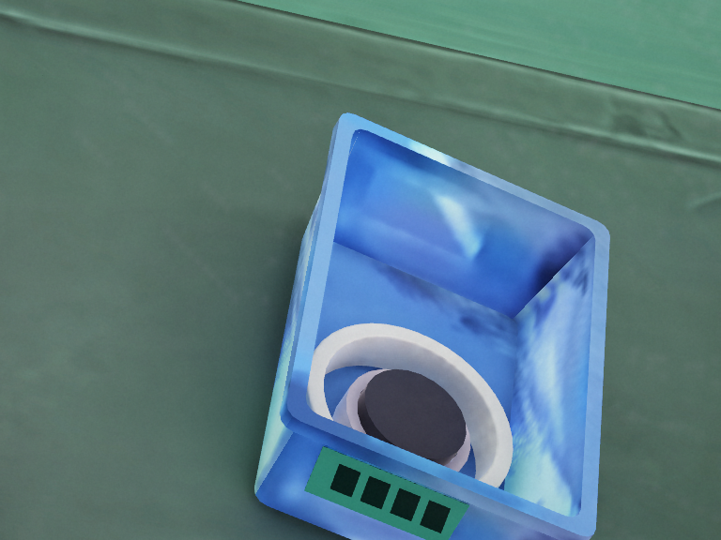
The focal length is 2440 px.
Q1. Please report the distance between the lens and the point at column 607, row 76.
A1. From the lens, the point at column 607, row 76 is about 46.1 in away.

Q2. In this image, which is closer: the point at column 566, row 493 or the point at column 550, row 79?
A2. Measured from the camera, the closer of the point at column 566, row 493 and the point at column 550, row 79 is the point at column 566, row 493.

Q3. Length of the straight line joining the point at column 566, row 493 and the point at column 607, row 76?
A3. Measured point to point, the point at column 566, row 493 and the point at column 607, row 76 are 13.4 in apart.

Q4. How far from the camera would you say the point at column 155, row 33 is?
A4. In camera coordinates, the point at column 155, row 33 has a depth of 40.7 in.

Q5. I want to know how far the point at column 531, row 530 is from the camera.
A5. The distance from the camera to the point at column 531, row 530 is 34.0 in.

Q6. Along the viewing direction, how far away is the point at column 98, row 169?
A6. The range from the camera to the point at column 98, row 169 is 37.8 in.

